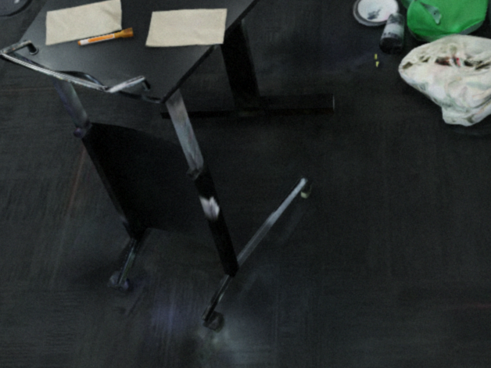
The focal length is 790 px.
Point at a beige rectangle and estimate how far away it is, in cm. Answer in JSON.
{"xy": [164, 22], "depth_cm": 169.9}
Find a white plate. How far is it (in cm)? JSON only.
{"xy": [378, 12], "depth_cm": 305.5}
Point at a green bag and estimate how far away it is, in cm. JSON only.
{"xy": [456, 4], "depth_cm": 284.3}
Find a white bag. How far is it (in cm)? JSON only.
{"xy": [477, 64], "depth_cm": 265.2}
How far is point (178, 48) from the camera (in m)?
1.649
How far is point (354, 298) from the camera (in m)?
2.331
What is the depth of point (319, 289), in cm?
235.9
